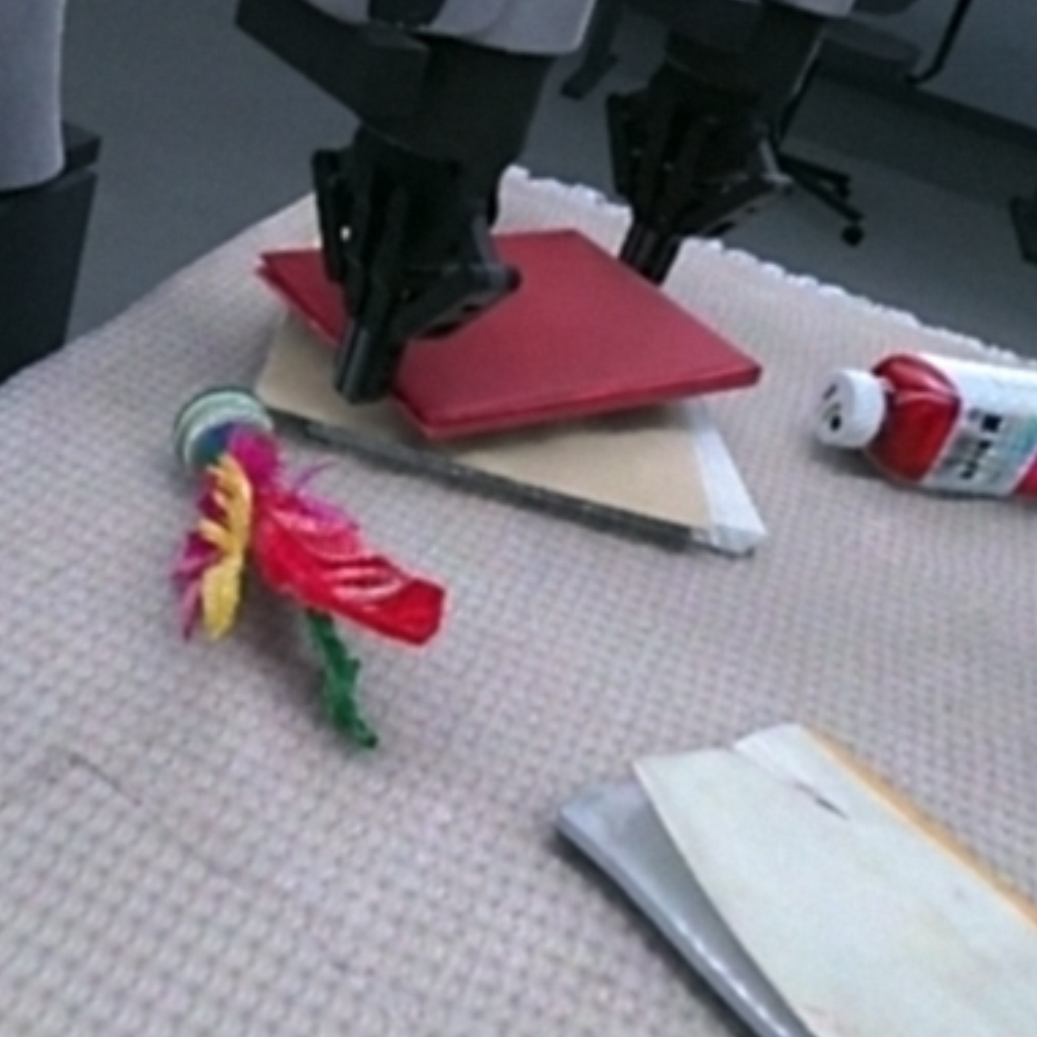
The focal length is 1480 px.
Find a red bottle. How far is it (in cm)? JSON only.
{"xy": [970, 420], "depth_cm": 77.7}
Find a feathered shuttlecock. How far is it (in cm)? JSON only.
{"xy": [330, 553], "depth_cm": 51.4}
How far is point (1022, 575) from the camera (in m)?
0.747
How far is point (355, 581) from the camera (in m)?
0.490
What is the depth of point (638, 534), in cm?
67.8
